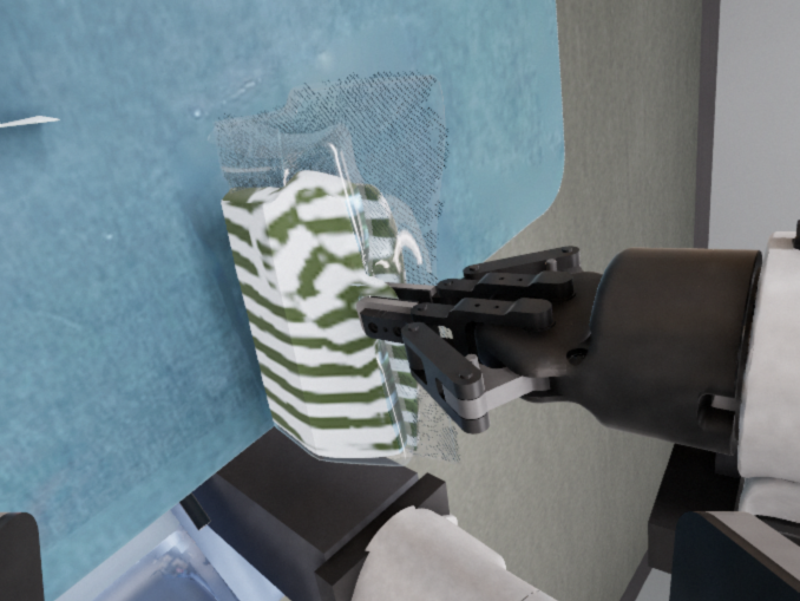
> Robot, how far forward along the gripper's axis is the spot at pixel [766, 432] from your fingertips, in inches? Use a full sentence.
Along the gripper's pointing direction, the spot at pixel [766, 432] lies ahead of the fingertips by 3.4 inches.
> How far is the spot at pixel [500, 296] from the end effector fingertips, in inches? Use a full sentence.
The Euclidean distance from the gripper fingertips to the spot at pixel [500, 296] is 7.9 inches.
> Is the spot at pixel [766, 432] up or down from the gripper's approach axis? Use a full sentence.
To aim directly at the spot at pixel [766, 432], the end effector must shift, in its own frame, down.
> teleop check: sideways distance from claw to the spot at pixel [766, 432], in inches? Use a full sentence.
The TCP must translate sideways to align with the spot at pixel [766, 432], by 4.9 inches right.
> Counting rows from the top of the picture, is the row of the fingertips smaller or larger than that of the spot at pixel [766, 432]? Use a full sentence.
The row number is larger for the fingertips.
